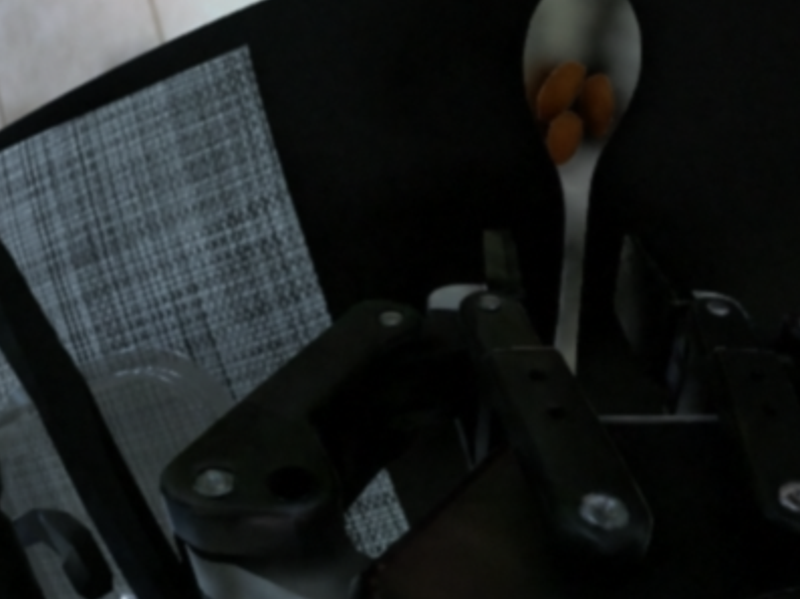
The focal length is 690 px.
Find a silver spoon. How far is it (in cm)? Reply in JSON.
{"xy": [591, 35], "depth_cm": 18.8}
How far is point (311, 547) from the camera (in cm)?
7.8
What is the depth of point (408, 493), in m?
0.204
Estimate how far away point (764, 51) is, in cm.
19.8
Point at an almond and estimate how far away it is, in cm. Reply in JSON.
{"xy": [557, 93], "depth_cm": 18.4}
